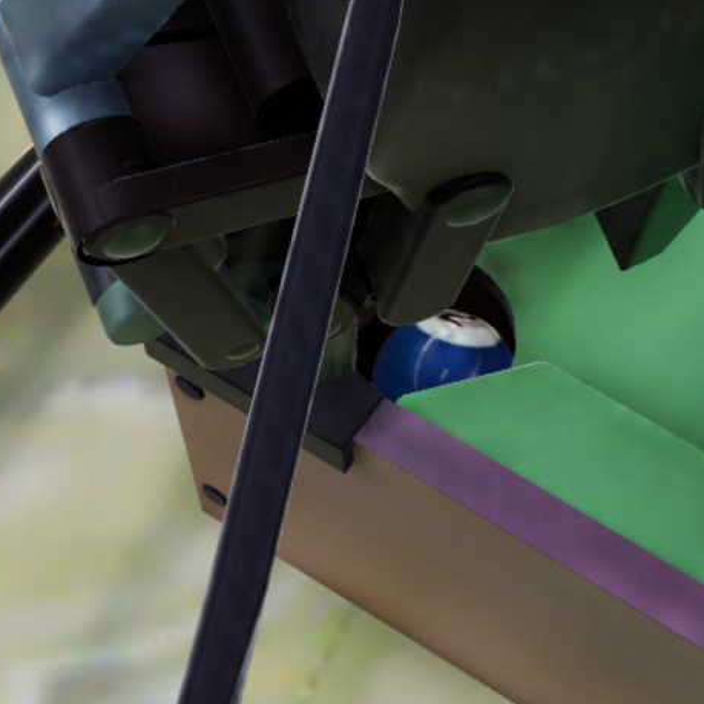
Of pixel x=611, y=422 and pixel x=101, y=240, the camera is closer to pixel x=101, y=240.
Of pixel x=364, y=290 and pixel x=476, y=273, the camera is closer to pixel x=364, y=290.
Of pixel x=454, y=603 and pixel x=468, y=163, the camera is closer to pixel x=468, y=163.
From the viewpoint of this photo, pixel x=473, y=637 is 0.356 m away.
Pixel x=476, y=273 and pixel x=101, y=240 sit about 0.154 m from each other.
